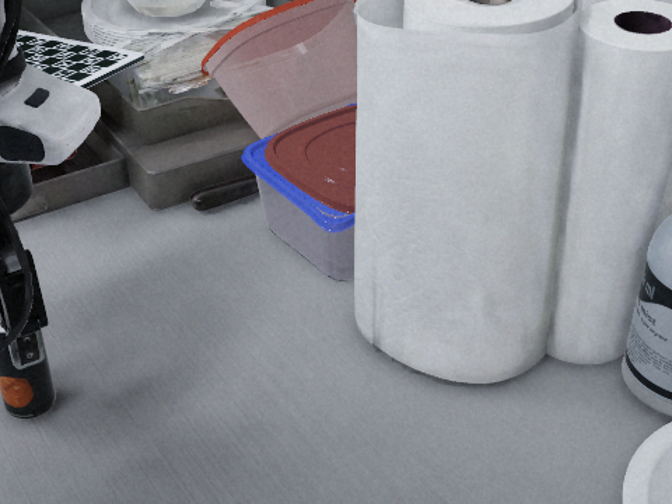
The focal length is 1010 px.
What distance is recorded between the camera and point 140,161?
1.013 m

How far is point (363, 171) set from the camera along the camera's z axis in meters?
0.765

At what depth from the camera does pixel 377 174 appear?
0.749 meters

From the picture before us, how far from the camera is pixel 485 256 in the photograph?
745 mm

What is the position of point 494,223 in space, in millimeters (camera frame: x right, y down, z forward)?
(114, -21, 730)

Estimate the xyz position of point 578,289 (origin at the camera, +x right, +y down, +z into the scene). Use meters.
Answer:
(0.189, 0.029, 0.795)

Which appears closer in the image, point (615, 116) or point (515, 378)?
point (615, 116)

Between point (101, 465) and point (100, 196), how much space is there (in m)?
0.376

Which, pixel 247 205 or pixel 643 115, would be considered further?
pixel 247 205

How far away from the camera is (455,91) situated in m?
0.683

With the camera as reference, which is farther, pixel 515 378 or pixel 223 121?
pixel 223 121

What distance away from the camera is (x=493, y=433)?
773 mm

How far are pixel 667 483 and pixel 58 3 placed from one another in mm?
966

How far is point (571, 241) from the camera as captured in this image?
0.778 m

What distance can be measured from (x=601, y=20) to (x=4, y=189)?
1.389 feet

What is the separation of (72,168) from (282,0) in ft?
1.221

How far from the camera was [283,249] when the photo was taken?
967 mm
